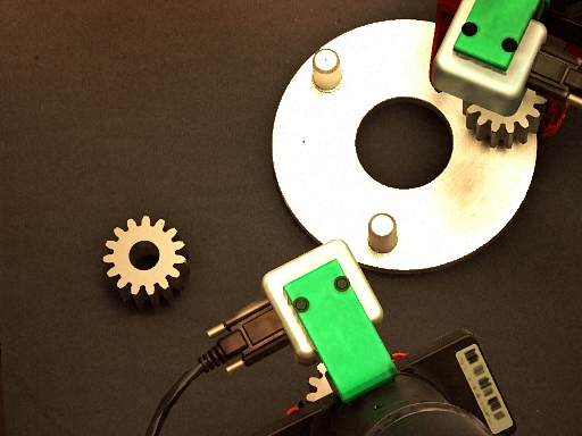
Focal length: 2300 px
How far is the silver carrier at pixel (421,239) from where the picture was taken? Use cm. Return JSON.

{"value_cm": 117.9}

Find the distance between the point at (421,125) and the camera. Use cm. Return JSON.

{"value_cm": 120.6}

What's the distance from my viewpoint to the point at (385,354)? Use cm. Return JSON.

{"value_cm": 97.6}

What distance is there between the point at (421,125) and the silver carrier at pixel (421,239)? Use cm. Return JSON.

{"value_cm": 6.5}

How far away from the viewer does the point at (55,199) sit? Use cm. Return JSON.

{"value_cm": 120.5}

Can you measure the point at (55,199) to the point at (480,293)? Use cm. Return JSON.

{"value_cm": 22.7}

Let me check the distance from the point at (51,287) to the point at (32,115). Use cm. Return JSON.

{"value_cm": 9.6}

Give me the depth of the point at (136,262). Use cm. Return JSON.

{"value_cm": 119.3}

